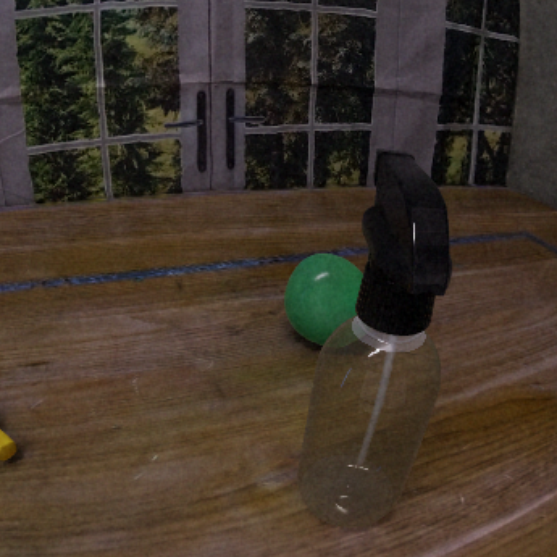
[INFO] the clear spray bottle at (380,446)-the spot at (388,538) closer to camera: clear spray bottle at (380,446)
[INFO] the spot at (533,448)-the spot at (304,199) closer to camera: spot at (533,448)
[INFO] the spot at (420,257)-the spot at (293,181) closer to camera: spot at (420,257)
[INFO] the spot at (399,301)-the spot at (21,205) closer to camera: spot at (399,301)
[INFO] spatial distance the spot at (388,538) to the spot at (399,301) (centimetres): 14.0
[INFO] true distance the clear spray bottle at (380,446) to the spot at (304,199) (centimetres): 57.6
